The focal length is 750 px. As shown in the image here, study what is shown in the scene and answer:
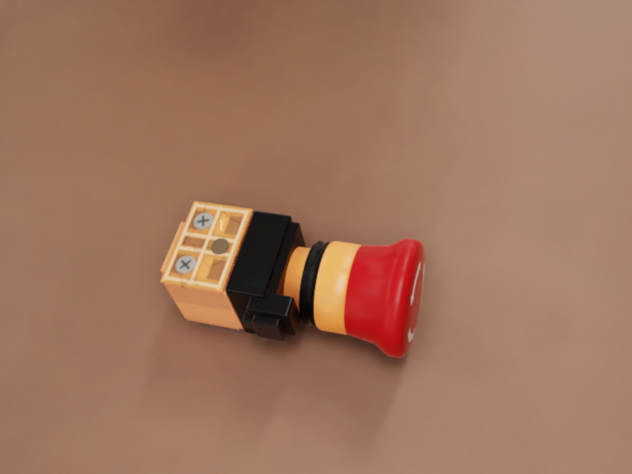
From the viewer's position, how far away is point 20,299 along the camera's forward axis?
10.94 inches

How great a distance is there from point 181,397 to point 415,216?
0.351ft

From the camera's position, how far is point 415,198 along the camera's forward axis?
0.936 feet

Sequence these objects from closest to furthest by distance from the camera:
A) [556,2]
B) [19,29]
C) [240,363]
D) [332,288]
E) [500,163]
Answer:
[332,288] → [240,363] → [500,163] → [556,2] → [19,29]

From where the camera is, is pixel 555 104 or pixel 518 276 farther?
pixel 555 104

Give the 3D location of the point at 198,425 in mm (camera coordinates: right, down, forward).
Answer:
(-38, 61, 245)

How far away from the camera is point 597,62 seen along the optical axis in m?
0.314

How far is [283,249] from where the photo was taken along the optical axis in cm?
24.0

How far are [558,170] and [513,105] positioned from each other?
3.6 cm

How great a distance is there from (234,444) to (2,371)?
0.088 m

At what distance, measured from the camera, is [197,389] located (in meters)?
0.252

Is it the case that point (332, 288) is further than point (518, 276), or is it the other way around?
point (518, 276)

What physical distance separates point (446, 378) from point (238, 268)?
0.077 metres

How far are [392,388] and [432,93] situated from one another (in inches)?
5.14

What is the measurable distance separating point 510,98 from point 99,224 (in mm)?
173

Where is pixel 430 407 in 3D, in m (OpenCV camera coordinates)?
(0.037, 0.055, 0.241)

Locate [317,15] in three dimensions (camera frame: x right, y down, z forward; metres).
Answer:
(0.001, -0.102, 0.346)

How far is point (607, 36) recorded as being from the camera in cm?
32.1

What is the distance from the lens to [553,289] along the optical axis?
259 mm

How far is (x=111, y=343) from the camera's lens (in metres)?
0.264

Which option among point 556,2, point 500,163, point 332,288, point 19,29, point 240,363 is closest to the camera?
point 332,288

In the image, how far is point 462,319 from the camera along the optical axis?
256mm

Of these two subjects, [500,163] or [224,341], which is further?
[500,163]
